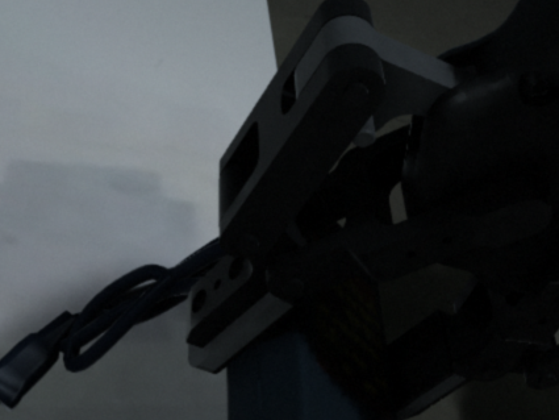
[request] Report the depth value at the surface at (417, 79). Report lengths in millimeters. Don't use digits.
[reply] one hundred eighty-five millimetres
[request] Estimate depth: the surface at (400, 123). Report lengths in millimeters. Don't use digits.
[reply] two thousand fifty-six millimetres
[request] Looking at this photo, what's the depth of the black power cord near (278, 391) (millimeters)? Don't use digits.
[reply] two hundred twenty-six millimetres
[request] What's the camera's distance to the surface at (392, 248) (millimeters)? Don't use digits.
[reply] two hundred four millimetres
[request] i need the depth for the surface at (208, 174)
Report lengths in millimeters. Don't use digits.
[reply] seven hundred twenty-two millimetres
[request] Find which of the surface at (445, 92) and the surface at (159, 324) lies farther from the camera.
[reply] the surface at (159, 324)
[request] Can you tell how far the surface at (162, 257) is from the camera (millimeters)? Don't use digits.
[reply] six hundred fifty-seven millimetres
